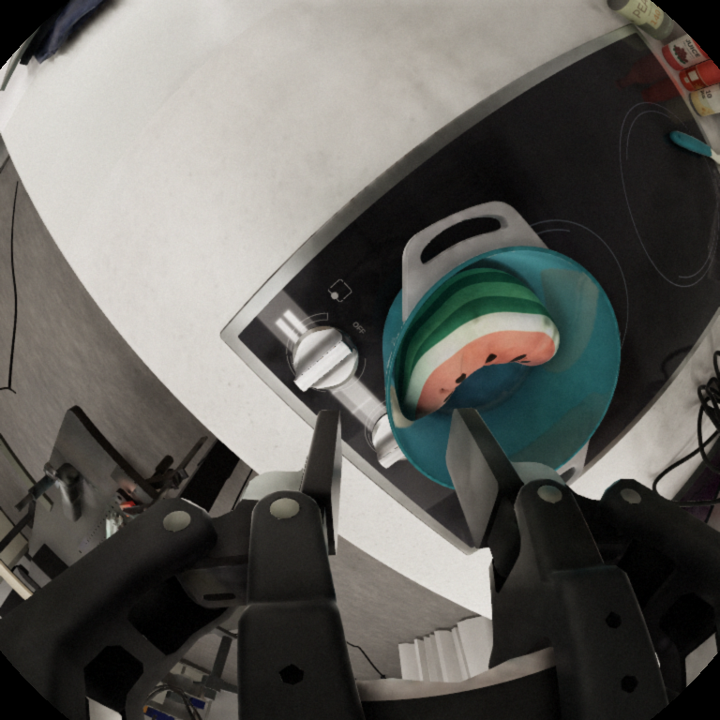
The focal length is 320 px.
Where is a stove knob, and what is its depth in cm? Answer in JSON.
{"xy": [311, 359], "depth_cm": 19.2}
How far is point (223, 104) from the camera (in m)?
0.152
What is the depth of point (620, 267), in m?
0.177
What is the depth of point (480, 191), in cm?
16.8
